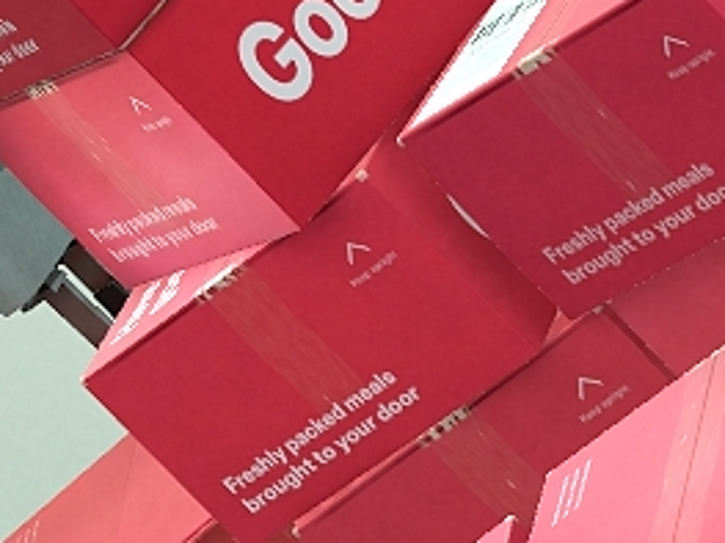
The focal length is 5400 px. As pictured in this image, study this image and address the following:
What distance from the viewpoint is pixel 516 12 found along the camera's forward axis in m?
3.852

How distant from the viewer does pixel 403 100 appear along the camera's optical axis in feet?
12.725

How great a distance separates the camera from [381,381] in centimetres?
392.4

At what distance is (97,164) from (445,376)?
0.304m

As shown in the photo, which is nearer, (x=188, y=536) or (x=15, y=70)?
(x=15, y=70)

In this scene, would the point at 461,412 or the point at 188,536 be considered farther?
the point at 188,536

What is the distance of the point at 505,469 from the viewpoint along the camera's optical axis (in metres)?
3.940

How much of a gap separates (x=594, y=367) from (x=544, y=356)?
37 mm

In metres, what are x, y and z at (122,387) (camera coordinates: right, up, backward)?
(-0.177, -0.086, -3.988)

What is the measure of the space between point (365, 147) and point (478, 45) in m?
0.109

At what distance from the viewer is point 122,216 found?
157.81 inches

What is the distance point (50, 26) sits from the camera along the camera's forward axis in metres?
3.840

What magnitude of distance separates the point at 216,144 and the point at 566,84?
0.263m

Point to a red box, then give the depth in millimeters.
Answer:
(660, 119), 3705 millimeters

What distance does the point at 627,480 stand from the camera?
11.469 ft

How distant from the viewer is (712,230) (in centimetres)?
375.1

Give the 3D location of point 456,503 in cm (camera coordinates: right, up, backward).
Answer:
(6.9, -17.0, -396.1)
